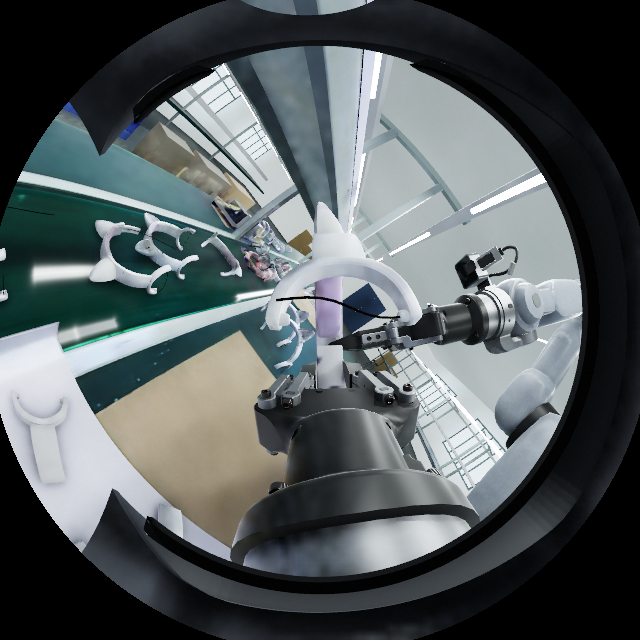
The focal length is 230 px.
**Question:** Please give distance of the cat ear headband near [102, 268] from the white headband near [220, 244]. [centimeters] No need to be exact.
**Answer:** 56 cm

**Question:** need distance the point at [75, 277] to the point at [101, 196]
[centimeters] No need to be exact.
**Answer:** 25 cm

**Question:** Which of the white headband near [220, 244] or the cat ear headband near [102, 268] is the shorter distance from the camera?
**Answer:** The cat ear headband

